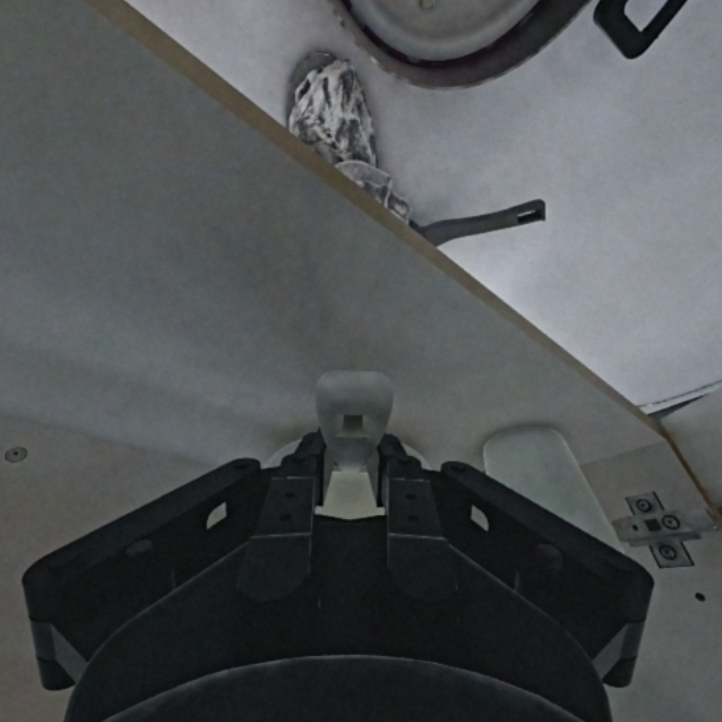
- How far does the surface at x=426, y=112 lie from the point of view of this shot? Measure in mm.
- 382 millimetres
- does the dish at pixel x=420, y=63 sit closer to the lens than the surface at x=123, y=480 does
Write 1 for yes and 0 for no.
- 0
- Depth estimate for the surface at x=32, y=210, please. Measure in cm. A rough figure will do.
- 13 centimetres
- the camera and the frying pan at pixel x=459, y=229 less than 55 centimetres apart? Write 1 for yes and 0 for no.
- 1
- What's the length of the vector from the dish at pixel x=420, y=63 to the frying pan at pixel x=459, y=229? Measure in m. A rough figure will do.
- 0.18 metres
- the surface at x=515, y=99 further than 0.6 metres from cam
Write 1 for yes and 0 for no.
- 0
